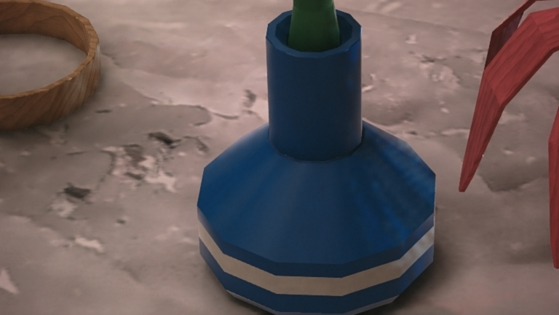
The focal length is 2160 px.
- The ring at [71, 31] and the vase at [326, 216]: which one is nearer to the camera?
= vase
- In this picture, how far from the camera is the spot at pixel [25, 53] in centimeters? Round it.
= 90
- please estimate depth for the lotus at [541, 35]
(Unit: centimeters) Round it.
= 72
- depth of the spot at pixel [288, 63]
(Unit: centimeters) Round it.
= 72
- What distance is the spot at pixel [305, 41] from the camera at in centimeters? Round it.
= 73
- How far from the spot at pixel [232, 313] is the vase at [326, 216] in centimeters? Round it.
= 5
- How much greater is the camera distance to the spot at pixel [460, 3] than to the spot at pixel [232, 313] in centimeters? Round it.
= 16
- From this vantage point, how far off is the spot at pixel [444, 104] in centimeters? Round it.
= 86
